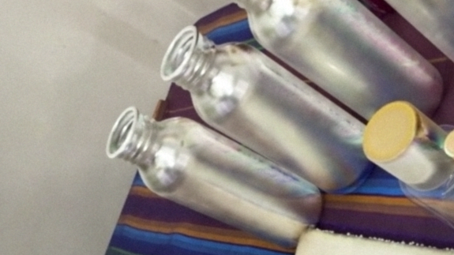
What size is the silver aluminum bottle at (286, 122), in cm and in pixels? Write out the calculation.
True size ≈ 15.6 cm
Opposite edges: (170, 45), (367, 176)
Size in the image = √((367 − 170)² + (176 − 45)²) = 237 px
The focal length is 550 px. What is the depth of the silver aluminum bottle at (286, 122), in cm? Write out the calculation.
Distance from the camera = focal length × true size / size in the image = 550 × 15.6 / 237 = 36.2 cm
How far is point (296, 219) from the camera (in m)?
0.386
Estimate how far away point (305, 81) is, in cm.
48.6
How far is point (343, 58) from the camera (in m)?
0.312
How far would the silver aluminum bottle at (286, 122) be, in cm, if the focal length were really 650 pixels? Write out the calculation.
Distance from the camera = focal length × true size / size in the image = 650 × 15.6 / 237 = 42.8 cm
